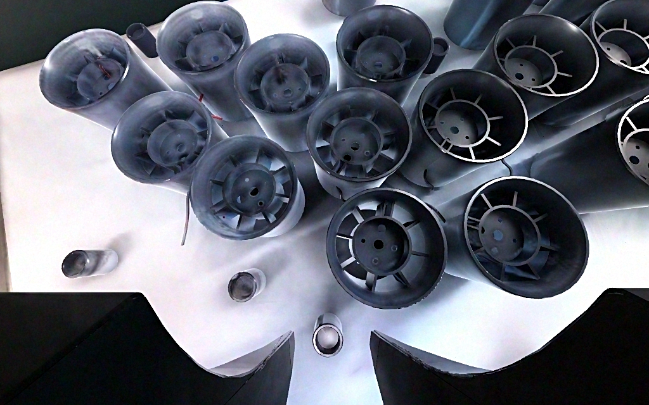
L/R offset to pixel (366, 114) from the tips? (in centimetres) About 2.2 centimetres to the right, I think.
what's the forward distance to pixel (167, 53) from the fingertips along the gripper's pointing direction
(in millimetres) It's 66 millimetres.
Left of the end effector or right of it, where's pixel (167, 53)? Left, that's it.
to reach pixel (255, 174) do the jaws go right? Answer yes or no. no
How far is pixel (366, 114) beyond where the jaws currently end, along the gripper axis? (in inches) Around 2.2 inches forward.
